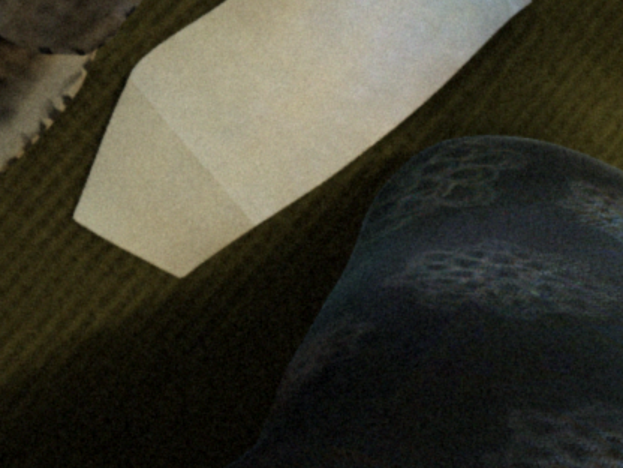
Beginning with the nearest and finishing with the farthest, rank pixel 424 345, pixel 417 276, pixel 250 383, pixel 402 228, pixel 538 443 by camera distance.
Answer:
pixel 538 443 → pixel 424 345 → pixel 417 276 → pixel 402 228 → pixel 250 383

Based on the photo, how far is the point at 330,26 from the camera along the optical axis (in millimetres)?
891

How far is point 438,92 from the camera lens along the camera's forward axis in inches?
35.77

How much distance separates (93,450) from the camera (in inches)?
33.32

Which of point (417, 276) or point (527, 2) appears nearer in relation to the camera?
point (417, 276)

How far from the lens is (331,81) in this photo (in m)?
0.889

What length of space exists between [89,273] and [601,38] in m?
0.231

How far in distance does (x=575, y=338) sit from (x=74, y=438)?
0.765 ft

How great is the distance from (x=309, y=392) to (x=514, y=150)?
21.8cm

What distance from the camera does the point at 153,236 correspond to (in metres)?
0.867

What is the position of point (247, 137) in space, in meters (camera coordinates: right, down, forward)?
(-0.024, -0.037, 0.877)

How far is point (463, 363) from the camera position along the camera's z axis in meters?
0.667

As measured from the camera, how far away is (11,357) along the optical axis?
0.846 metres

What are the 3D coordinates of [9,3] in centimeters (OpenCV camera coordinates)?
(-9.6, -7.3, 72.7)

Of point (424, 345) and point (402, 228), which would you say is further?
point (402, 228)

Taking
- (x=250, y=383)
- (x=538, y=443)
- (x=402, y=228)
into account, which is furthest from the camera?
(x=250, y=383)

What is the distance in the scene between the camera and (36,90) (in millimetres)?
813

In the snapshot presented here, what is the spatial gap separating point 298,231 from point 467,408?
0.823ft

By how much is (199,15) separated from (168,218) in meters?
0.081

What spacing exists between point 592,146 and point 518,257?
0.177 metres

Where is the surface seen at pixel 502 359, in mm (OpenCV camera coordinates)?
(56, 37, 670)

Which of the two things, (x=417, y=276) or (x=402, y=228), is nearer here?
(x=417, y=276)

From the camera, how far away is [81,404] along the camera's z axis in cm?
84.9
